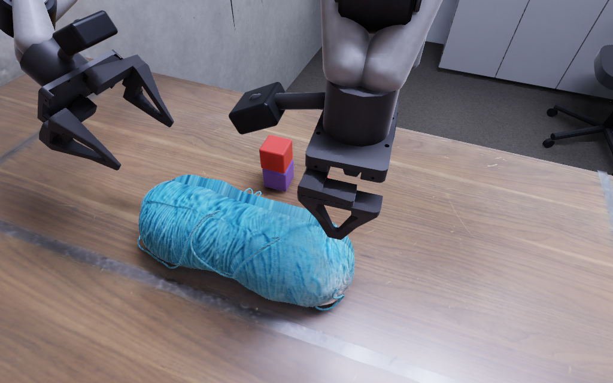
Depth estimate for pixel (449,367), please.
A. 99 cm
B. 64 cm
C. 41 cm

C

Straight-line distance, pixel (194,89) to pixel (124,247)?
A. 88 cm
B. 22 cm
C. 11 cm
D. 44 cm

D

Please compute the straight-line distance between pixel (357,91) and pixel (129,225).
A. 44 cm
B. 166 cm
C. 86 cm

A

